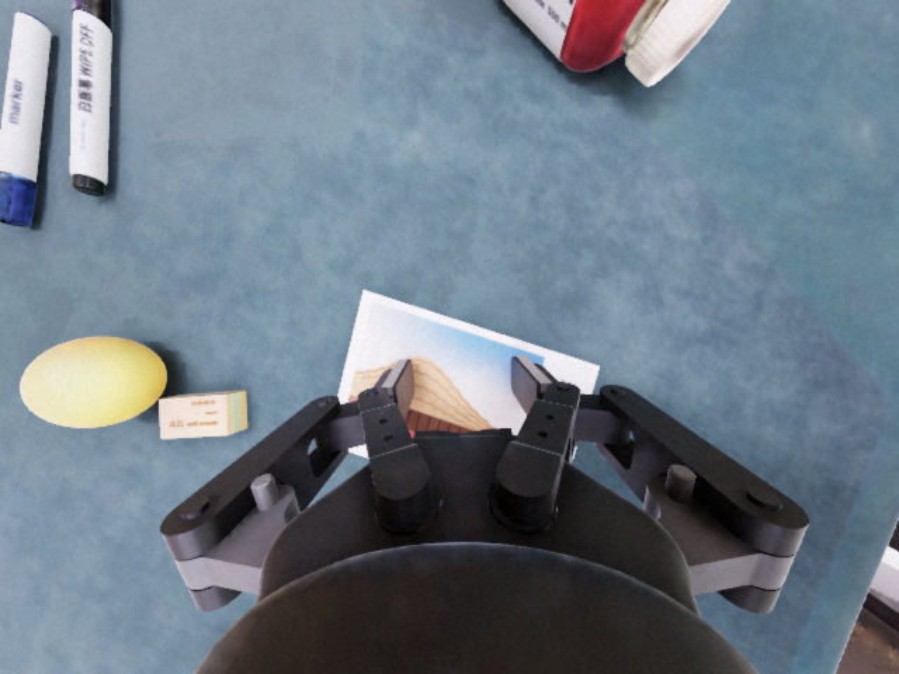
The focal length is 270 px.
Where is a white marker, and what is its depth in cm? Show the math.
Pixel: (18, 131)
Edge pixels: (16, 173), (32, 15)
Size in the image = √((32 - 16)² + (173 - 15)²) = 159 px
Physical size ≈ 10.6 cm
Depth = focal length × physical size / size in the image = 270 × 10.6 / 159 = 18.0 cm
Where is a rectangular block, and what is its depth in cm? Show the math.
Pixel: (186, 419)
Edge pixels: (201, 393), (204, 436)
Size in the image = √((204 - 201)² + (436 - 393)²) = 43 px
Physical size ≈ 2.5 cm
Depth = focal length × physical size / size in the image = 270 × 2.5 / 43 = 15.7 cm
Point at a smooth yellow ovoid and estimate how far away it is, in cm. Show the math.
Pixel: (84, 399)
Edge pixels: (93, 337), (93, 426)
Size in the image = 426 - 337 = 89 px
Physical size ≈ 4.7 cm
Depth = focal length × physical size / size in the image = 270 × 4.7 / 89 = 14.3 cm
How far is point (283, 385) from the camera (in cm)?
17.0
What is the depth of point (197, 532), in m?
0.06
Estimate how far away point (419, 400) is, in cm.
16.1
